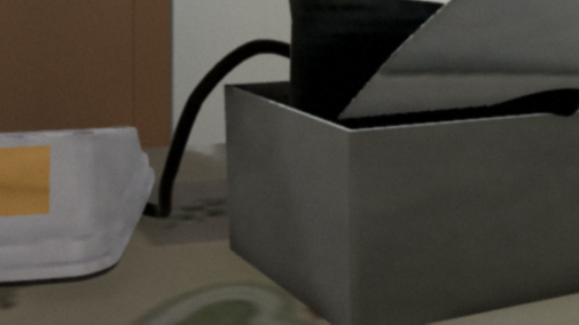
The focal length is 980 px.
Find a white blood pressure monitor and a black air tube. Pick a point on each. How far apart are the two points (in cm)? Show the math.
White blood pressure monitor: at (55, 212), depth ≈ 36.6 cm
Black air tube: at (174, 158), depth ≈ 40.8 cm
Offset in the image plane ≈ 4.1 cm
Depth offset = 40.8 − 36.6 = 4.2 cm
Total distance = √(offset in the image plane² + depth offset²) = √(4.1² + 4.2²) = 5.9 cm
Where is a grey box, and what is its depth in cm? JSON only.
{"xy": [505, 224], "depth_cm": 35.0}
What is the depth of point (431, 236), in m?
0.34
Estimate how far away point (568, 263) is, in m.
0.37
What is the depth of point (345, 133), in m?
0.32
